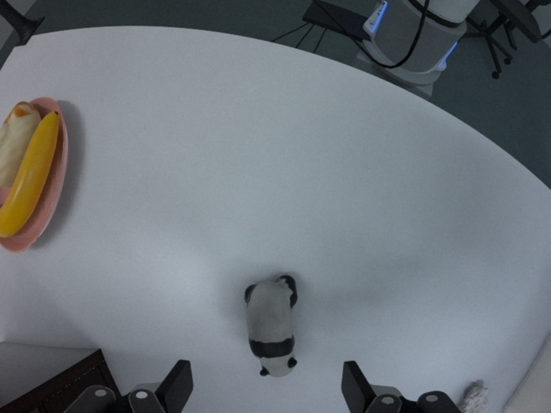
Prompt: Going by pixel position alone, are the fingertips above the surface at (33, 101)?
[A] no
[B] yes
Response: A

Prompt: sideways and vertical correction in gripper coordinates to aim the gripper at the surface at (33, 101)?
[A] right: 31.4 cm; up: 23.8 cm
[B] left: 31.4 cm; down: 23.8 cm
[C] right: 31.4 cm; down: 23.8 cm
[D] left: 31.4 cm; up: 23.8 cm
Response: D

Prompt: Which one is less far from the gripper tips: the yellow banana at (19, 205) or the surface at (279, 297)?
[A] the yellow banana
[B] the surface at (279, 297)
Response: B

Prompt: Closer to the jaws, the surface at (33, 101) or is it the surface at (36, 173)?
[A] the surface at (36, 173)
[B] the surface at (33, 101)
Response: A

